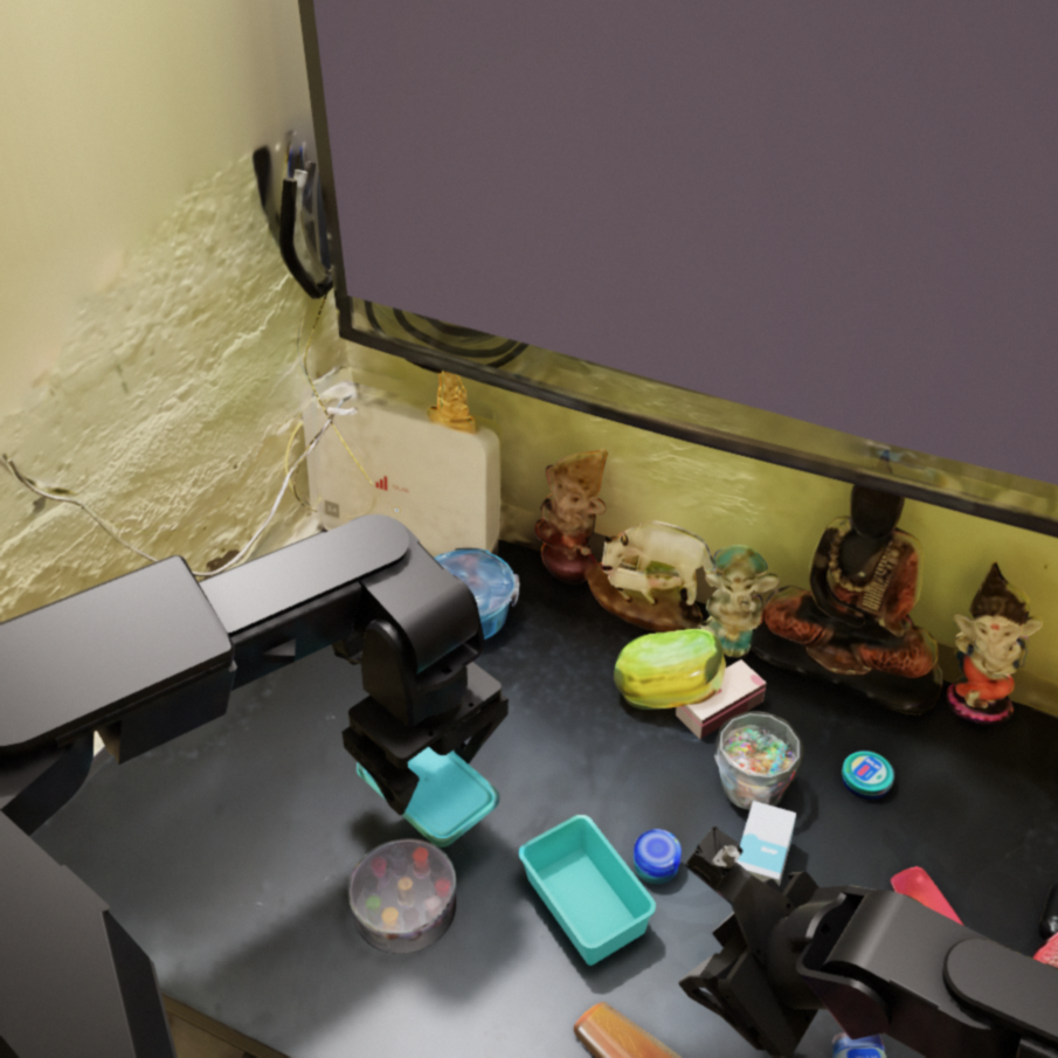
Can you tell how far the black curved strip at <296, 265> is from the camera?
~110.1 cm
What's farther from the viewpoint: the teal plastic box at <571, 851> or the white cow figurine at <638, 581>?
The white cow figurine
How long would a straight line from the white cow figurine at <638, 581> to the black curved strip at <296, 265> be?
~44.2 cm
What is the longest measurement of the teal plastic box at <571, 851>?
~10.8 cm
